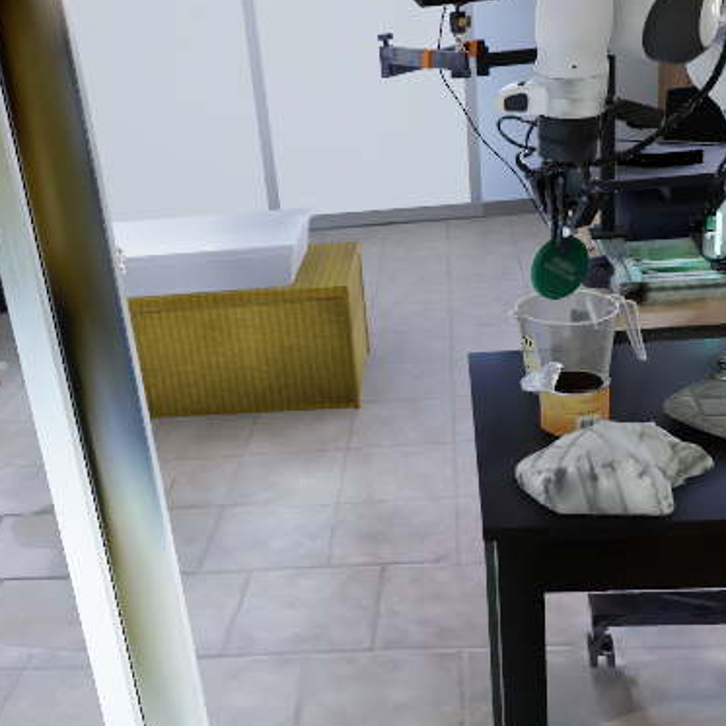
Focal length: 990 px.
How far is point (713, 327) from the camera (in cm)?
164.8
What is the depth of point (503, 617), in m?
1.113
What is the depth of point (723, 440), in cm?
118.0
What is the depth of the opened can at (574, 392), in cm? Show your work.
Physical size ≈ 8.9 cm
Edge pixels: (541, 405), (608, 380)
Size in pixels = √((608 - 541)² + (405 - 380)²) = 72 px
Depth = focal length × physical size / size in pixels = 990 × 8.9 / 72 = 122.4 cm
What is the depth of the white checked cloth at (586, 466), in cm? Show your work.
Physical size ≈ 21.4 cm
Edge pixels: (515, 465), (710, 470)
Size in pixels = √((710 - 515)² + (470 - 465)²) = 195 px
Depth = focal length × physical size / size in pixels = 990 × 21.4 / 195 = 108.6 cm
